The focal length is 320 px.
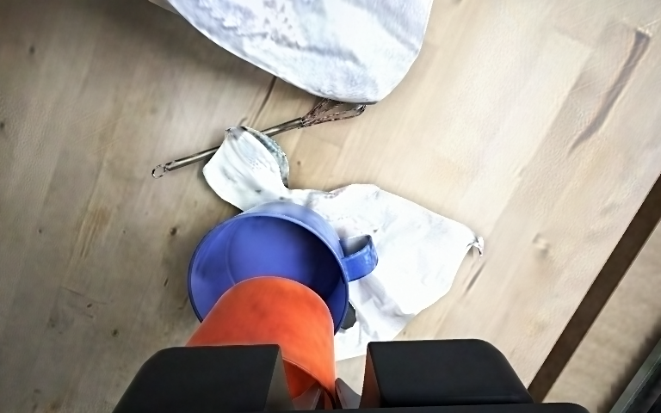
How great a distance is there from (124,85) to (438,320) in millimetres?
310

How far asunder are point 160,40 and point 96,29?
4.8 cm

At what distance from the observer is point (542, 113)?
0.239m

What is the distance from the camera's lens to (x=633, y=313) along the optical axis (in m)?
0.313

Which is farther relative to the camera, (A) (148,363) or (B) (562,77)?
(B) (562,77)

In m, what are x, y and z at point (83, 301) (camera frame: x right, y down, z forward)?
(-0.210, 0.081, 0.272)

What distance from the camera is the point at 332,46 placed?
0.190m

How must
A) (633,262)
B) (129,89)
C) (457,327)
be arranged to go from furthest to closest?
(633,262) > (457,327) > (129,89)

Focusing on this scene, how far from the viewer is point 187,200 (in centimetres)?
25.7

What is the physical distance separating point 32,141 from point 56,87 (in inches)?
1.88

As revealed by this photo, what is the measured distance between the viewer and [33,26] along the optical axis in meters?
0.240

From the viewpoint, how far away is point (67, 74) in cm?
24.5

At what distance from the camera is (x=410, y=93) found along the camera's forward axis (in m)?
0.239

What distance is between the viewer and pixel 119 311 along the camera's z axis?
27.3 centimetres

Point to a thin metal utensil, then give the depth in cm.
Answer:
(301, 121), 23.9 cm

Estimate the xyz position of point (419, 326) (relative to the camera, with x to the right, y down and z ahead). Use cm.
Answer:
(7.4, 10.0, 26.7)

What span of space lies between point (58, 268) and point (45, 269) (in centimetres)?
1.1

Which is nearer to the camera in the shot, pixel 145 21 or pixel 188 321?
pixel 145 21
